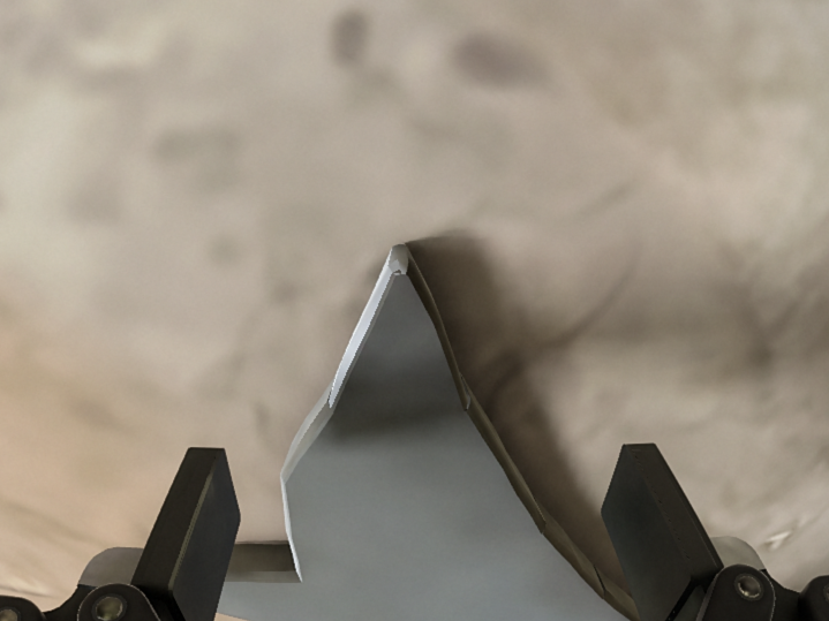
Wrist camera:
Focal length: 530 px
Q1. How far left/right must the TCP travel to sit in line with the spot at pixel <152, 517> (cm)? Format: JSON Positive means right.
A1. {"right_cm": -9.5}

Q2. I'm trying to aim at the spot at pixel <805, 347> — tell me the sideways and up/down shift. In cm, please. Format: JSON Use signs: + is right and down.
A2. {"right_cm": 13.1, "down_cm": -1.4}

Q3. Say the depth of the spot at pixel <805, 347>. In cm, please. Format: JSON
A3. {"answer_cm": 13.6}

